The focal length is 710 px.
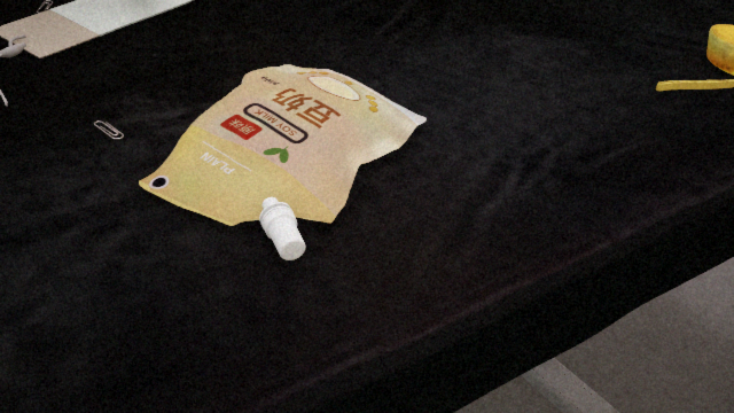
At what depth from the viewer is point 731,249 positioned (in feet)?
1.844

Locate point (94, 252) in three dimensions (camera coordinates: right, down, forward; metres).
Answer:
(-0.152, 0.026, 0.396)

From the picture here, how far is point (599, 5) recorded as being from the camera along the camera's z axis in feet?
2.618

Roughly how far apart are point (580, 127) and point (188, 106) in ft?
1.008

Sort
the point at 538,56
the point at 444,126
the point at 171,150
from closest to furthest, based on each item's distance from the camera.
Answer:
the point at 171,150, the point at 444,126, the point at 538,56

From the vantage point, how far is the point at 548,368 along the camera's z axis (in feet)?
4.265

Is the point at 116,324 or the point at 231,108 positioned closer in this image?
the point at 116,324

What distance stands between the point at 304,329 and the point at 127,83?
289 millimetres

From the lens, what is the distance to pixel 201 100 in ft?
1.777

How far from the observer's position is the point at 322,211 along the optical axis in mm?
432

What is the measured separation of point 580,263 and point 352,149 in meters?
0.165

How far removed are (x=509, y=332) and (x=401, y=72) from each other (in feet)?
0.929

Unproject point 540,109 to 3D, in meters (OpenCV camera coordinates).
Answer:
(0.143, -0.080, 0.585)

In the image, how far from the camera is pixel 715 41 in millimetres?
673

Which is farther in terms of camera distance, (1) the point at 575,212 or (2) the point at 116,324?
(1) the point at 575,212

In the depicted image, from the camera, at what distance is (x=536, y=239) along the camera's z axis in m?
0.446

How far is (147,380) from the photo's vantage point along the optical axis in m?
0.331
